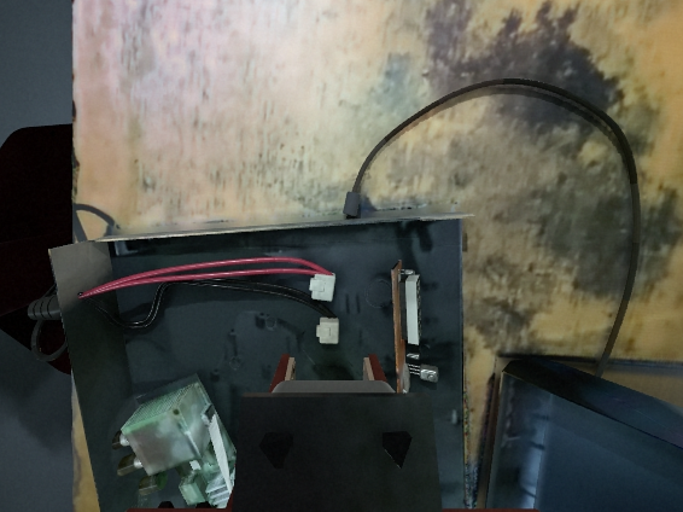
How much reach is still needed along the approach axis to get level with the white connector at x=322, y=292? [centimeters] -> about 4.3 centimeters
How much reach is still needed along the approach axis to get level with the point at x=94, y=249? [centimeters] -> about 4.1 centimeters
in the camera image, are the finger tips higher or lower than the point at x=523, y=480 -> higher
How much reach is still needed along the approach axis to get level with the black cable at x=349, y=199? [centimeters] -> about 4.8 centimeters
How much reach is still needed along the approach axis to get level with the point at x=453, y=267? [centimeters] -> about 5.1 centimeters
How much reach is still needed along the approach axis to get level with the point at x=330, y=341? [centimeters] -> about 4.3 centimeters
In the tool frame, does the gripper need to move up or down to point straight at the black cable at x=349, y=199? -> up
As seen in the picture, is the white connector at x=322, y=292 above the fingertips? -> yes
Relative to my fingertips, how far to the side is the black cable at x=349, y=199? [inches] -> right: 0.5 inches
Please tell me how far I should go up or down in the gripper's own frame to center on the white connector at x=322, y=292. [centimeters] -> up: 2.4 centimeters
